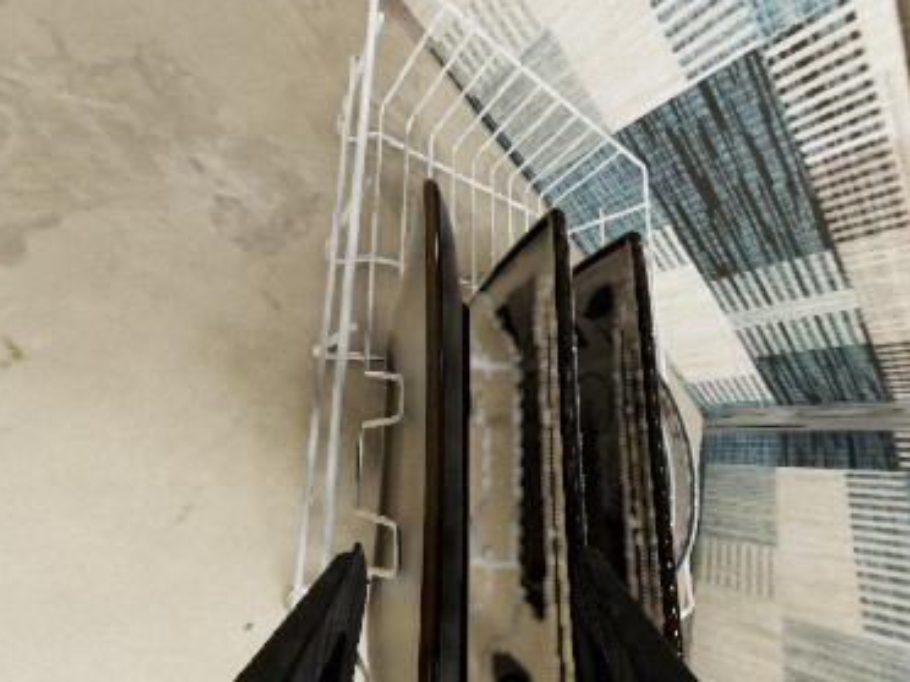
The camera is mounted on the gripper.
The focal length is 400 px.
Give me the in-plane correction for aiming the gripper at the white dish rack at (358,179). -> 6.0 cm left, then 8.1 cm up
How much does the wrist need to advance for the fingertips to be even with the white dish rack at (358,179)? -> approximately 15.8 cm
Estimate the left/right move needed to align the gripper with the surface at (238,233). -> 16.0 cm left
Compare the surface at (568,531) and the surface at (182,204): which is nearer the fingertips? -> the surface at (568,531)
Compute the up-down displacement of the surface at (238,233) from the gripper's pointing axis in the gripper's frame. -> 4.5 cm up
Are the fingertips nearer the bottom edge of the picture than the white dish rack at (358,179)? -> yes
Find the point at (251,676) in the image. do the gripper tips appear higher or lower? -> higher
